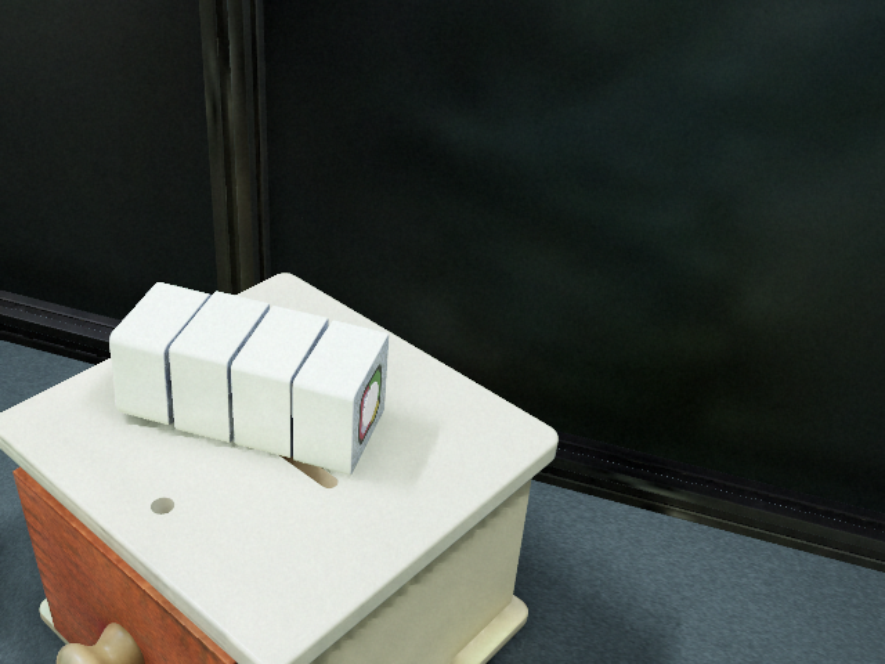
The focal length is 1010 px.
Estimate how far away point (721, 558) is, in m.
0.473
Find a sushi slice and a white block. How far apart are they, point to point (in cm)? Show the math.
Sushi slice: at (277, 335), depth: about 34.6 cm
White block: at (169, 307), depth: about 35.3 cm
Difference in the image plane: about 4.0 cm
Depth difference = 35.3 - 34.6 = 0.7 cm
Straight-line distance = sqrt(difference in the image plane^2 + depth difference^2) = sqrt(4.0^2 + 0.7^2) = 4.1 cm
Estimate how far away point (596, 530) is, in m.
0.480
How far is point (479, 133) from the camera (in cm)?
43.6
